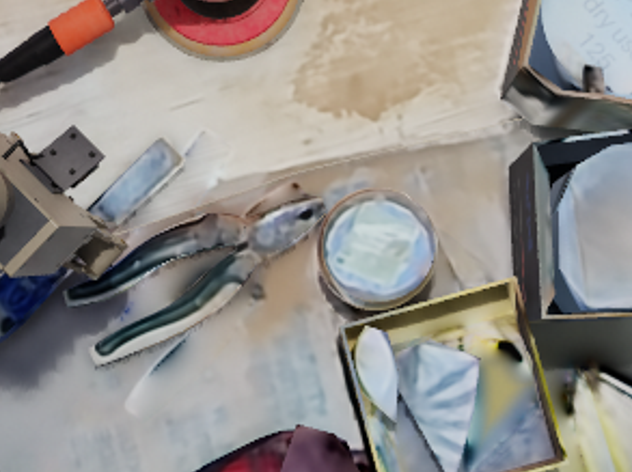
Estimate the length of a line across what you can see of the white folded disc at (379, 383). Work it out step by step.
Real size: about 6.5 cm
Edge pixels: (365, 325), (387, 415)
Apparent size = sqrt((387 - 365)^2 + (415 - 325)^2) = 93 px
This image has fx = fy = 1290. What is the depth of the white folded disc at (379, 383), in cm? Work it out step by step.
Distance from the camera = focal length * real size / apparent size = 1290 * 6.5 / 93 = 90.2 cm
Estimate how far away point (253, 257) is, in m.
0.947
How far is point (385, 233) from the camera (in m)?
0.891
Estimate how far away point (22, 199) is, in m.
0.697
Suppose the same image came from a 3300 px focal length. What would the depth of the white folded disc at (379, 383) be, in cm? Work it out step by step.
Distance from the camera = focal length * real size / apparent size = 3300 * 6.5 / 93 = 230.6 cm
